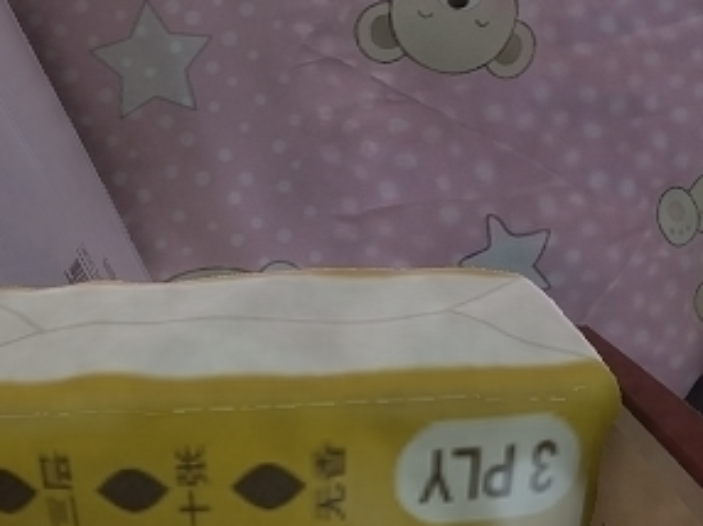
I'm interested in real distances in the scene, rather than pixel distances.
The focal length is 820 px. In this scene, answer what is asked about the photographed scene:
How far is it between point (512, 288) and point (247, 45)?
17.0cm

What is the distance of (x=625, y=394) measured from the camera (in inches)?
2.21

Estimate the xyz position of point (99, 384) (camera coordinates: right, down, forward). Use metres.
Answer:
(-0.016, 0.008, 0.049)

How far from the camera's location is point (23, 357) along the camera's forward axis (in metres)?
0.053

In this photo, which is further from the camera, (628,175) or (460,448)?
(628,175)

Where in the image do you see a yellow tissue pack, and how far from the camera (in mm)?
[114, 505], 50 mm

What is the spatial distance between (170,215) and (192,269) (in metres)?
0.017

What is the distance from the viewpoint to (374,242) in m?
0.236

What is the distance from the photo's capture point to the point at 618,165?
0.247 metres

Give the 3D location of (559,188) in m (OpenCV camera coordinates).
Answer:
(0.064, -0.023, 0.246)

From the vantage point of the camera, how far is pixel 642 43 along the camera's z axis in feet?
0.775

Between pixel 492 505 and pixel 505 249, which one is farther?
pixel 505 249

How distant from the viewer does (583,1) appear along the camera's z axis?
0.230m

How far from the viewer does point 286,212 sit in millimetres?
234

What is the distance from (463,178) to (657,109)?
2.65 inches

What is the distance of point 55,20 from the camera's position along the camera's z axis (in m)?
0.209

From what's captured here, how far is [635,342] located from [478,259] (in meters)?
0.065
